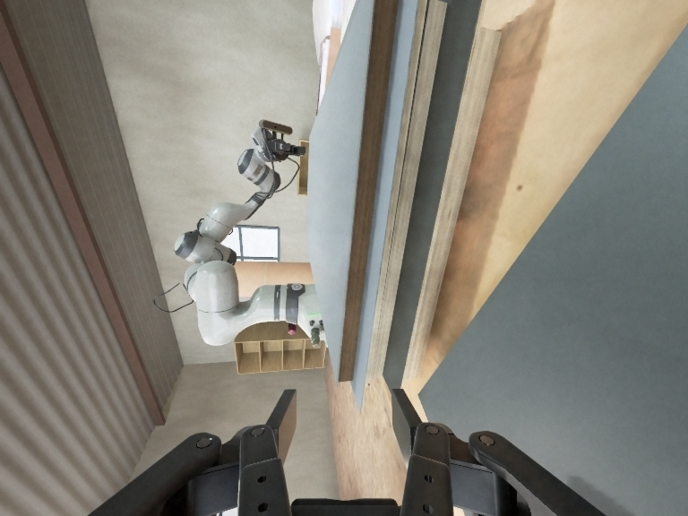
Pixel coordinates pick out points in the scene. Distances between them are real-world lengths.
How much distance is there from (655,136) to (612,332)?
69 millimetres

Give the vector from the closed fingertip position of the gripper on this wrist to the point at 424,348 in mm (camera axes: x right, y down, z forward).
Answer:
(86, 11, 111)

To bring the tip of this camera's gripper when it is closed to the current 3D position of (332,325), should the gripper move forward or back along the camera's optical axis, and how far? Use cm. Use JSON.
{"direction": "forward", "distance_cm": 12.1}

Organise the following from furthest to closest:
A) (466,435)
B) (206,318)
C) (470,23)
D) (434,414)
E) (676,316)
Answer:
(206,318) → (434,414) → (466,435) → (470,23) → (676,316)

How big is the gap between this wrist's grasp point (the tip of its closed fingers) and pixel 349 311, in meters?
0.084

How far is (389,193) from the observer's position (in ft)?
0.520

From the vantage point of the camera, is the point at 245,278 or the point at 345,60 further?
the point at 245,278

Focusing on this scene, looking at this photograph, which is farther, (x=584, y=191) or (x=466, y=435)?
(x=466, y=435)

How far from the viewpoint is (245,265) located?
63.97 inches

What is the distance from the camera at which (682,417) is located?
0.234 feet

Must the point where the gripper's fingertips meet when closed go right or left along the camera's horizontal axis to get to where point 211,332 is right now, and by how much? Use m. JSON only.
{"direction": "left", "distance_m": 0.369}

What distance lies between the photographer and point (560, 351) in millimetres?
104

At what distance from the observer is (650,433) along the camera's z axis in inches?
3.05

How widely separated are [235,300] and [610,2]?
2.468ft

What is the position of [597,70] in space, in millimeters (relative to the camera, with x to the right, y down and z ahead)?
(123, -92, 113)

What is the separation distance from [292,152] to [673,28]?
2.850 feet

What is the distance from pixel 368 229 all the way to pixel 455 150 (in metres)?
0.093

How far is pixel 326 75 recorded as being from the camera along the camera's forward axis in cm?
129.2

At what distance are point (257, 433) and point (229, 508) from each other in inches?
0.92

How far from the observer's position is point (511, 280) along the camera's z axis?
127 mm

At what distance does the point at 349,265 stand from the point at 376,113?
117 millimetres

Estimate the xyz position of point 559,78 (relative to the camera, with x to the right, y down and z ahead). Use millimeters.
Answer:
(120, -100, 129)

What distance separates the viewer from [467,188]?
0.643 ft

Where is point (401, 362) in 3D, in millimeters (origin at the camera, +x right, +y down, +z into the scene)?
(53, 96, 213)

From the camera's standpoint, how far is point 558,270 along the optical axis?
0.105 meters

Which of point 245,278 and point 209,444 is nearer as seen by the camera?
point 209,444

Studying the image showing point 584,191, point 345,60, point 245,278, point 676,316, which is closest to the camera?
point 676,316
